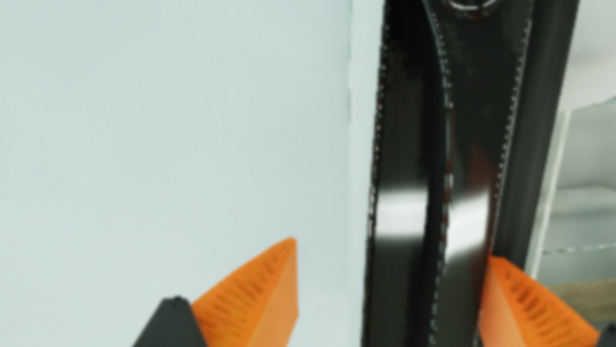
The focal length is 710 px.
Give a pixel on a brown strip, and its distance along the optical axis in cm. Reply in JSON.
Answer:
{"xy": [603, 299], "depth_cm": 92.3}

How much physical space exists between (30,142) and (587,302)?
858 millimetres

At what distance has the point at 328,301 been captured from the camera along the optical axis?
128.8 centimetres

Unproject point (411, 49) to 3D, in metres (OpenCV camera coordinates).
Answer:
(0.026, -0.031, 0.177)

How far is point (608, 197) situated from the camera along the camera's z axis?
106.2 centimetres

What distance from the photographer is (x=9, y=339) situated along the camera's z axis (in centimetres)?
137.4

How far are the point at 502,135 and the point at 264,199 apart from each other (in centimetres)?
102.5

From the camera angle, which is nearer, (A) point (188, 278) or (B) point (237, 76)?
(B) point (237, 76)

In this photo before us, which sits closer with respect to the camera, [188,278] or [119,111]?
[119,111]

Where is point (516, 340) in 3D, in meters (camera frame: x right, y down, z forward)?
(0.046, 0.037, 0.157)

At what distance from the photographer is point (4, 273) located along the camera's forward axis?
4.221 ft

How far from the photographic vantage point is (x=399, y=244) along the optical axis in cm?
21.0

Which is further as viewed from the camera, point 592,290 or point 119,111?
point 119,111

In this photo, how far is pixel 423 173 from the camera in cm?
19.7

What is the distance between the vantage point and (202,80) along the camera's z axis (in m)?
1.07

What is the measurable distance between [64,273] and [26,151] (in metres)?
0.25

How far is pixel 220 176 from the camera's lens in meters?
1.16

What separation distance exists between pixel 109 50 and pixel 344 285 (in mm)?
559
